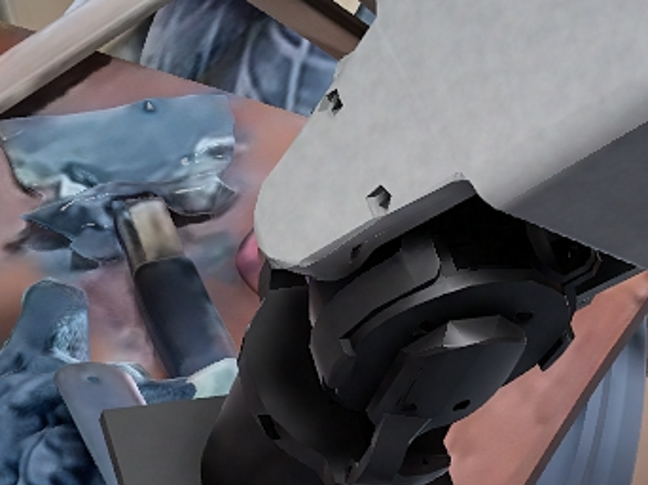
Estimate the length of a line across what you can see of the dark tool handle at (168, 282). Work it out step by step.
Real span ≈ 3.2 cm
Edge pixels: (136, 299), (196, 269)
Span in the image = sqrt((196 - 136)^2 + (299 - 269)^2) = 67 px
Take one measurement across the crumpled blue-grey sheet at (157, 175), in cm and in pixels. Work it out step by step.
Real span ≈ 10.3 cm
Edge pixels: (36, 193), (229, 165)
Span in the image = sqrt((229 - 36)^2 + (193 - 165)^2) = 195 px
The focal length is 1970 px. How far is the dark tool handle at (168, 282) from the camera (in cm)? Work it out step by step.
Depth = focal length * real span / span in the image = 1970 * 3.2 / 67 = 94.1 cm
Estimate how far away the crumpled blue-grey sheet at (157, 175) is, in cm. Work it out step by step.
Depth = focal length * real span / span in the image = 1970 * 10.3 / 195 = 104.1 cm
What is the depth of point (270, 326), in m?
0.538
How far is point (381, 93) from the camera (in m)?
0.451
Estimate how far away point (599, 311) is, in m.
0.994
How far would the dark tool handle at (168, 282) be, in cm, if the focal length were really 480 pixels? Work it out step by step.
Depth = focal length * real span / span in the image = 480 * 3.2 / 67 = 22.9 cm
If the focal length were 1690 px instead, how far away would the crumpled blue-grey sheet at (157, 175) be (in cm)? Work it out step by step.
Depth = focal length * real span / span in the image = 1690 * 10.3 / 195 = 89.3 cm
